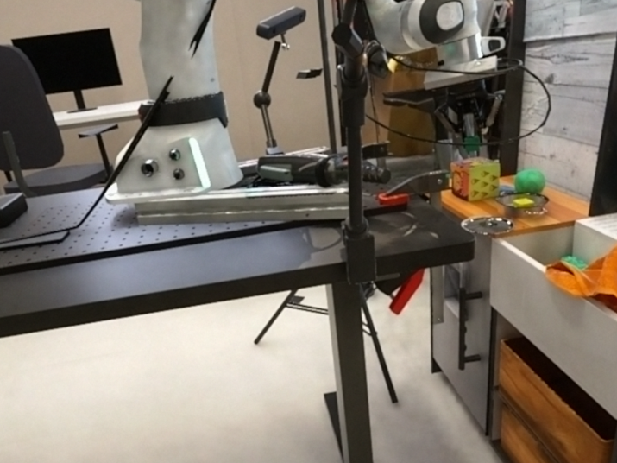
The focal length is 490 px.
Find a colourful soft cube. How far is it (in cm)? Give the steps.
Location: (475, 183)
Opposite edges: (476, 157), (485, 198)
Apparent size = √((485 − 476)² + (198 − 157)²) = 42 px
True size ≈ 10.0 cm
Distance = focal length × true size ÷ apparent size = 490 × 10.0 ÷ 42 = 116.7 cm
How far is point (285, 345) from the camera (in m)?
1.702
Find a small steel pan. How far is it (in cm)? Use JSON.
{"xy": [519, 213], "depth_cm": 98.0}
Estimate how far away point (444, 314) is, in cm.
129.8
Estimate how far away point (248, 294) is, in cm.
58.1
